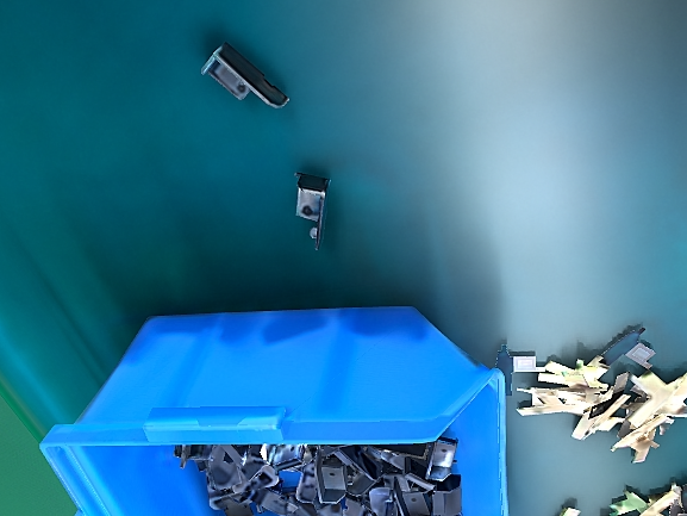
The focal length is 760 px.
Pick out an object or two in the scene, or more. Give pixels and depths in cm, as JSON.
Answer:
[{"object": "dark grey angular component", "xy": [388, 505], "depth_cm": 28.8}, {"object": "black housing", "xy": [255, 81], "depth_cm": 21.6}]

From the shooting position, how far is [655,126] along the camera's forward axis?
0.691 ft

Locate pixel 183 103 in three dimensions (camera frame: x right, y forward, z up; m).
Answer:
(-0.046, 0.232, 0.045)

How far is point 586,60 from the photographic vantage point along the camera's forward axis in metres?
0.204

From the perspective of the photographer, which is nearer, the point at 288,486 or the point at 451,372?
the point at 451,372

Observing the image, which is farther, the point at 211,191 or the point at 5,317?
the point at 5,317

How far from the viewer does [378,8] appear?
20.7 cm

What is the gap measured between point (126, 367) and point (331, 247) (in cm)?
7.7

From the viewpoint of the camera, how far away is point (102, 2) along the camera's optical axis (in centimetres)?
22.0

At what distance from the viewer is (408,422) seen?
0.668 ft

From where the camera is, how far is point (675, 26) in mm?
195

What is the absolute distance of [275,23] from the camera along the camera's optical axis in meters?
0.214

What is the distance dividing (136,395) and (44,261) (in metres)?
0.066

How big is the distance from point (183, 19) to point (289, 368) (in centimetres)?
10.4

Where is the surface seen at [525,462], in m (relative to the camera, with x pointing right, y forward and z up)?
(0.074, 0.296, -0.083)

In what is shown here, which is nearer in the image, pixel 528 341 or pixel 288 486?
pixel 528 341

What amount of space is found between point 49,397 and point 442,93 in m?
0.202

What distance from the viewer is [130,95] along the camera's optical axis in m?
0.234
